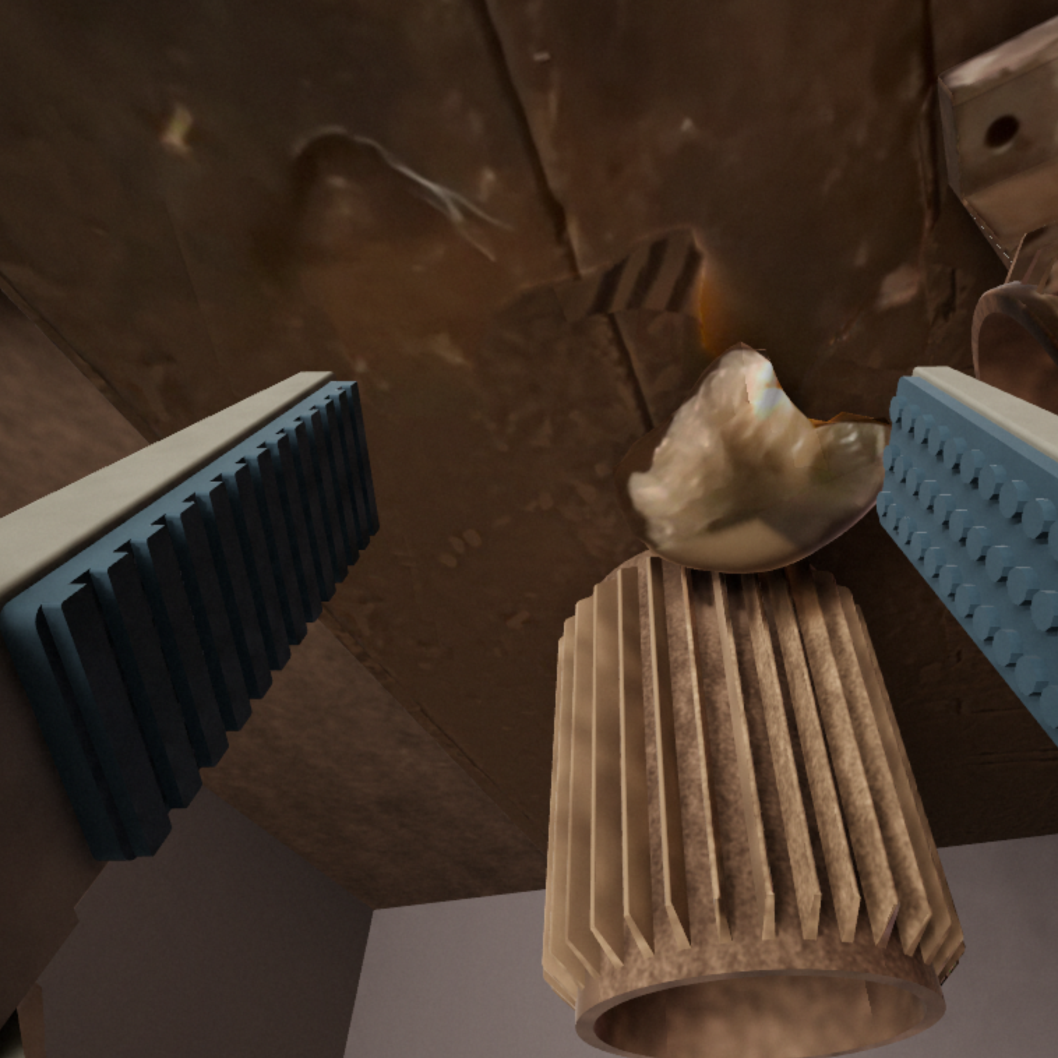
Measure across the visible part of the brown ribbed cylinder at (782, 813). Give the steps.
Physical span ≈ 15.7 cm
Edges: (550, 801), (927, 821)
Span in pixels = √((927 − 550)² + (821 − 801)²) = 378 px
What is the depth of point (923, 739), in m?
0.535
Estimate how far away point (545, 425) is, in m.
0.338
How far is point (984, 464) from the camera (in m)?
0.069
